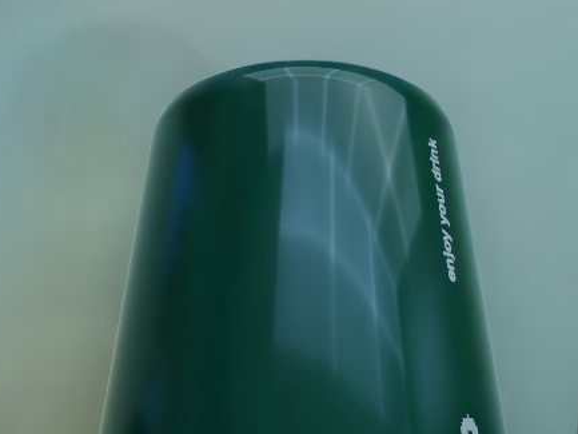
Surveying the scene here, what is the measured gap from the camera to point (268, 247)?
0.292 feet

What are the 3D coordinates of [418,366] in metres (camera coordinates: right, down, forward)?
(0.019, 0.022, 0.085)

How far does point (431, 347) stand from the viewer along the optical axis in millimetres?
87

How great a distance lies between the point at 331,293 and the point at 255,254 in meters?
0.013

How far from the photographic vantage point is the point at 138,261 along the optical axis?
10.5 cm

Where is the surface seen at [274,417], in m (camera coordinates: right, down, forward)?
(-0.002, 0.027, 0.079)

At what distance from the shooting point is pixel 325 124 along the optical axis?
0.097m

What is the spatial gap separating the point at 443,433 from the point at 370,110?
53 mm

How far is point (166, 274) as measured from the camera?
9.5cm

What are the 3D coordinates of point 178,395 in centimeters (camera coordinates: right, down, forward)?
(-1.6, 2.6, 8.5)

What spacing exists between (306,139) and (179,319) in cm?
3.5

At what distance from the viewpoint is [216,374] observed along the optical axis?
83 millimetres

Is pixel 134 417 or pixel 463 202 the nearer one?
pixel 134 417

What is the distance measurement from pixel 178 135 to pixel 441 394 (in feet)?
0.205

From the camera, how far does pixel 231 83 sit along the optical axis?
0.104 metres

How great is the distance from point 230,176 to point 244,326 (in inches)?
0.99

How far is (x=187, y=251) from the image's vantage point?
94 millimetres

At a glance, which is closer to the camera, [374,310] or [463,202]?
[374,310]

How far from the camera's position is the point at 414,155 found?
0.101 metres

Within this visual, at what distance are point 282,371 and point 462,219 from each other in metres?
0.046
